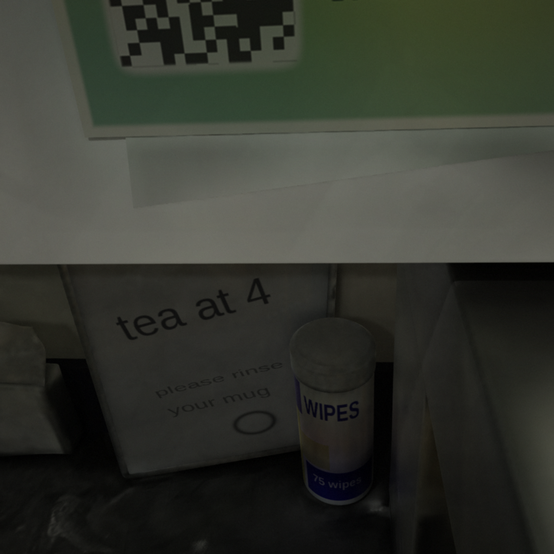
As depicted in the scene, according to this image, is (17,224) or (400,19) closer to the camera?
(400,19)

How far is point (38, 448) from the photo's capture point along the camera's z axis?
0.751 meters

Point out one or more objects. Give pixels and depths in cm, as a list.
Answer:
- wipes canister (325, 433): 60.9 cm

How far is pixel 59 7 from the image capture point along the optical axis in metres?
0.202

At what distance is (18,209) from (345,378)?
0.373 metres

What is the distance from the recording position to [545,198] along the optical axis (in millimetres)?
229

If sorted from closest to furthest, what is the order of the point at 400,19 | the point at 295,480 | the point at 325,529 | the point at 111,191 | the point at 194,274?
the point at 400,19 → the point at 111,191 → the point at 194,274 → the point at 325,529 → the point at 295,480

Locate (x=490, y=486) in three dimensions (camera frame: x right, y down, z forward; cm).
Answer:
(7.0, 6.9, 20.5)

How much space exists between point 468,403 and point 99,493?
0.583 m

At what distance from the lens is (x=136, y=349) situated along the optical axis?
630mm

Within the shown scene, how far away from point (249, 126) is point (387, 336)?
0.490 meters

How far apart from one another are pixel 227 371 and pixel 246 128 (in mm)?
470

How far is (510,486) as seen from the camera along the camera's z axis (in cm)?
18.2

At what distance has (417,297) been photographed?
371 mm

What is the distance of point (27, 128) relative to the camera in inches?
9.00

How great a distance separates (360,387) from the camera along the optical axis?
1.903 ft

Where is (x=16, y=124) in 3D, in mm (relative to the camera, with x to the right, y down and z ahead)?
(-95, -56, 228)

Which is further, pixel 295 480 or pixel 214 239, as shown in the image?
pixel 295 480
